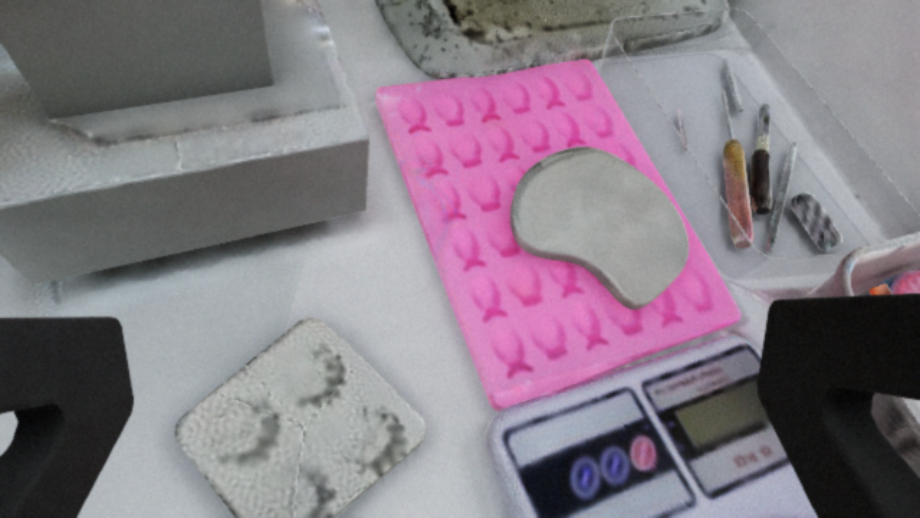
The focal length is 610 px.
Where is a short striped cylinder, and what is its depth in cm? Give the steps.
Position in the image: (808, 217)
Opposite edges: (797, 195), (836, 248)
Span in the image = √((836 - 797)² + (248 - 195)²) = 66 px
Physical span ≈ 3.6 cm
Distance from the camera = focal length · physical span / span in the image = 610 · 3.6 / 66 = 33.3 cm
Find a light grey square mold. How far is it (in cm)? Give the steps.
Position in the image: (259, 452)
Opposite edges: (244, 365), (354, 500)
Span in the image = √((354 - 244)² + (500 - 365)²) = 174 px
Physical span ≈ 7.4 cm
Distance from the camera = focal length · physical span / span in the image = 610 · 7.4 / 174 = 25.9 cm
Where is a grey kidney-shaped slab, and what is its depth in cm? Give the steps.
Position in the image: (646, 245)
Opposite edges: (523, 177), (684, 266)
Span in the image = √((684 - 523)² + (266 - 177)²) = 184 px
Physical span ≈ 9.5 cm
Distance from the camera = focal length · physical span / span in the image = 610 · 9.5 / 184 = 31.5 cm
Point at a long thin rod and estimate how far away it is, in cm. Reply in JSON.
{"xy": [775, 219], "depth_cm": 35.0}
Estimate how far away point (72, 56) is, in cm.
21.0
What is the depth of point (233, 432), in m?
0.250
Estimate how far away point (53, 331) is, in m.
0.071
